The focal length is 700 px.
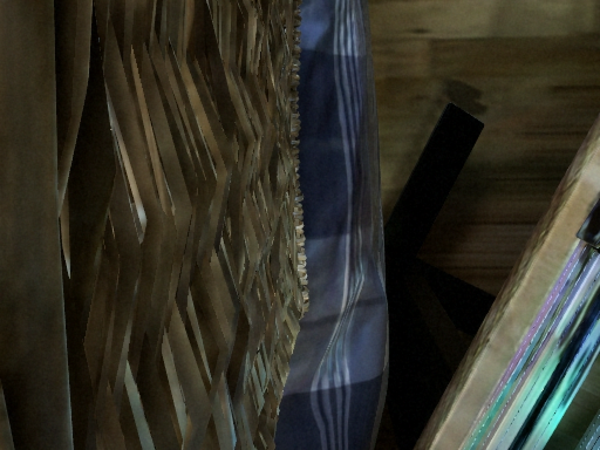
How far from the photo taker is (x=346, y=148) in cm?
61.8

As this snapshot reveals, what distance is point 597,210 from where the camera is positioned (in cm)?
50.1

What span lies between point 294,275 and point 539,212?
872 mm

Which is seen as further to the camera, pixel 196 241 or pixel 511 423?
pixel 511 423

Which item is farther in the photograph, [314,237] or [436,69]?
[436,69]

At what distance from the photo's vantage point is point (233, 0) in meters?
0.256

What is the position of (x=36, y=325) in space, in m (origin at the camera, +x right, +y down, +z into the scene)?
(-0.017, 0.007, 0.045)

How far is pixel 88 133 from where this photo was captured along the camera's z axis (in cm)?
6.2

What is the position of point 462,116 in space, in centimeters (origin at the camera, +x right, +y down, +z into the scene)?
(26.0, -17.4, 112.2)

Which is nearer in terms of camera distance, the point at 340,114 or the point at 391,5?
the point at 340,114

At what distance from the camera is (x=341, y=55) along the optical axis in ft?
2.051

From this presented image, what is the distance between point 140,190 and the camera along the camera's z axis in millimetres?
95

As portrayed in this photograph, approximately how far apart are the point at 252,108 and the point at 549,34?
108.4 cm

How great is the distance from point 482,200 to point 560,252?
77.0cm

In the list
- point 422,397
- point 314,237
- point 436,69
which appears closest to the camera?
point 314,237

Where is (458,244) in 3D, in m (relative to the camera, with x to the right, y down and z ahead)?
(0.293, 0.036, 1.289)

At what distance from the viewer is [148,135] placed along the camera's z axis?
0.104 m

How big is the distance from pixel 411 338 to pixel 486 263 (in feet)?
1.869

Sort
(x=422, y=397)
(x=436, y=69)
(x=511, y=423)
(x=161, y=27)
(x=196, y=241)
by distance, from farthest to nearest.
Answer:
1. (x=436, y=69)
2. (x=422, y=397)
3. (x=511, y=423)
4. (x=196, y=241)
5. (x=161, y=27)

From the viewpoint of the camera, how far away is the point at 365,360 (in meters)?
0.679

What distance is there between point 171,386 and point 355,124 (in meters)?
0.526

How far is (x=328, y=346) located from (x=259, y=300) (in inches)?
13.79

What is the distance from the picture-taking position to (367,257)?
2.164 ft
